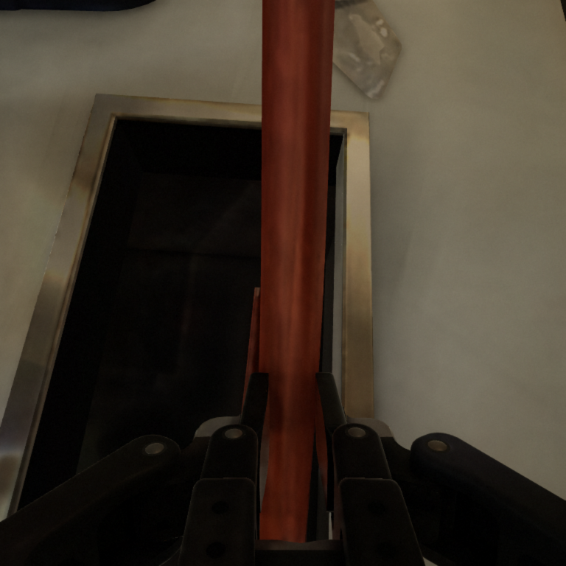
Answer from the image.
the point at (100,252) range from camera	27 cm.
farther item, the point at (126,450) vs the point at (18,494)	The point at (18,494).
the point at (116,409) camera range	53 cm.
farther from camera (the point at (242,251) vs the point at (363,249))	The point at (242,251).
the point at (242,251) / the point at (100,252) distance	33 cm.
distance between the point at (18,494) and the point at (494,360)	25 cm.
